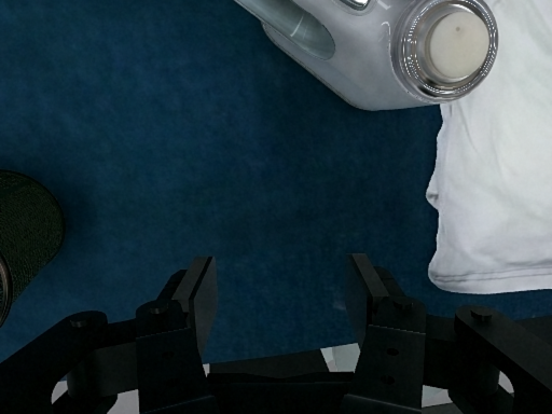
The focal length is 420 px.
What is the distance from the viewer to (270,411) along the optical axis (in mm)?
77

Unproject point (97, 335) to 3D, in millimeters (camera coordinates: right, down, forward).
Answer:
(-44, 32, 104)

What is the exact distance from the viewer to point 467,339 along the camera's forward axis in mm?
103

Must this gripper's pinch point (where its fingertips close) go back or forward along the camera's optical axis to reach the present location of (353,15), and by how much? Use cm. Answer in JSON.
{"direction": "forward", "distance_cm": 5.9}

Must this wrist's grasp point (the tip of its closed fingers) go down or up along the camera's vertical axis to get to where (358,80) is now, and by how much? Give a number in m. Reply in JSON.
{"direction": "up", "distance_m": 0.106}

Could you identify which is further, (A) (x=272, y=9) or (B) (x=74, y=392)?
(A) (x=272, y=9)

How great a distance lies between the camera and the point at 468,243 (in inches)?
14.12

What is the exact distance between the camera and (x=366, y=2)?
20.5cm

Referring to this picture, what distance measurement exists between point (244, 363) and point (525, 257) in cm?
32.8

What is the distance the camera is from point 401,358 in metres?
0.082

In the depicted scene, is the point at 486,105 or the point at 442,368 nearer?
the point at 442,368

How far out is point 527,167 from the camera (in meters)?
0.349

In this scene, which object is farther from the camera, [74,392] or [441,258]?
[441,258]

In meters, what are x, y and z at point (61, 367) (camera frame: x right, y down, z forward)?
(-0.047, 0.035, 0.093)

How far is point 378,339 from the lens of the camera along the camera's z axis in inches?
3.47

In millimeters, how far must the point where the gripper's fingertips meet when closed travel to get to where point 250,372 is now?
380

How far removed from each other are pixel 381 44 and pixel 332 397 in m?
0.191

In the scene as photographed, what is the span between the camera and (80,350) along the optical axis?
0.323ft

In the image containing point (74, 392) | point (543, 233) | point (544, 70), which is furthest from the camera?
point (543, 233)

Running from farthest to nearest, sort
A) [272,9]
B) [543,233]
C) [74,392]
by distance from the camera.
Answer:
[543,233], [272,9], [74,392]

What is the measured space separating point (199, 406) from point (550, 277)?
415mm

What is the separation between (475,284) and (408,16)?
10.24 inches

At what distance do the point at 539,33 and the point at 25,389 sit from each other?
0.380m

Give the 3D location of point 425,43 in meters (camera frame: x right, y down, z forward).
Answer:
(0.074, -0.080, 0.207)

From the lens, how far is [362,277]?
0.132m

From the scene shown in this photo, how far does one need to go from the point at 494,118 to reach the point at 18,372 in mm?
349

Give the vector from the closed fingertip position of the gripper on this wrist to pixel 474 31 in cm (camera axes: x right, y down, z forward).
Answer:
(9.5, -11.3, 4.9)
